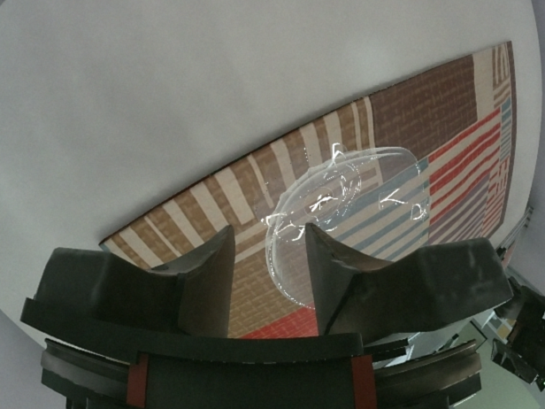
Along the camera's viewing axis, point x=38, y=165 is 5.0 inches out.
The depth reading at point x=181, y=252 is 7.4 inches.
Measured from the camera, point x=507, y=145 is 10.5 inches away.
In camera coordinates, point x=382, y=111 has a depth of 7.1 inches.
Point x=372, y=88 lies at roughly 6.9 inches from the camera.
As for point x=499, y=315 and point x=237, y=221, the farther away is point x=499, y=315.
